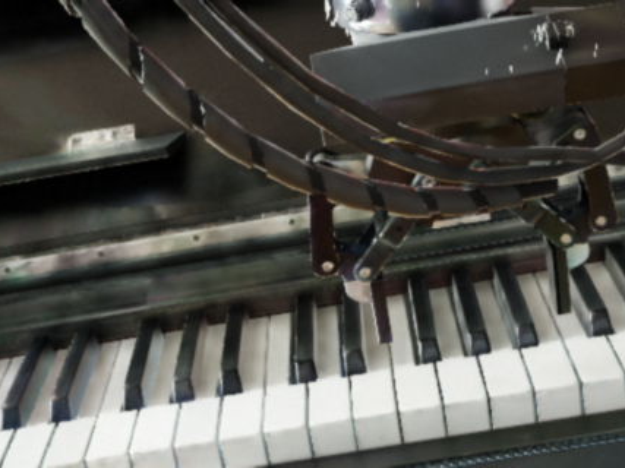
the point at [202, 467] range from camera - 68.7 centimetres.
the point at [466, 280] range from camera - 79.0 centimetres.
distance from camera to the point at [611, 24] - 53.7 centimetres.
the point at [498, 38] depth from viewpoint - 54.0 centimetres.
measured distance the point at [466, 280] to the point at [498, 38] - 27.2 centimetres.
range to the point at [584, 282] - 75.3 centimetres.
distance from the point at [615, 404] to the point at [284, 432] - 17.1 centimetres.
